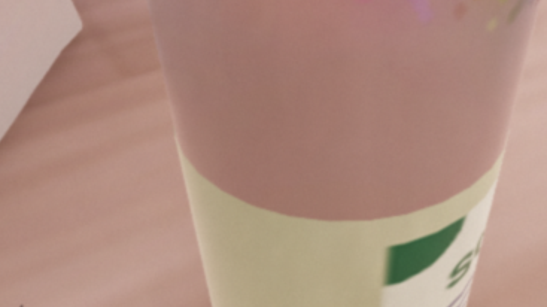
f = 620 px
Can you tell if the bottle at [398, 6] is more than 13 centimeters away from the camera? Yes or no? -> no
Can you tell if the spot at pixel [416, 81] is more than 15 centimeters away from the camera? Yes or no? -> no
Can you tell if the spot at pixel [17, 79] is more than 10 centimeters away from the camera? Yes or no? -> yes
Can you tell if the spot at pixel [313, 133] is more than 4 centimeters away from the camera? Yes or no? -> yes
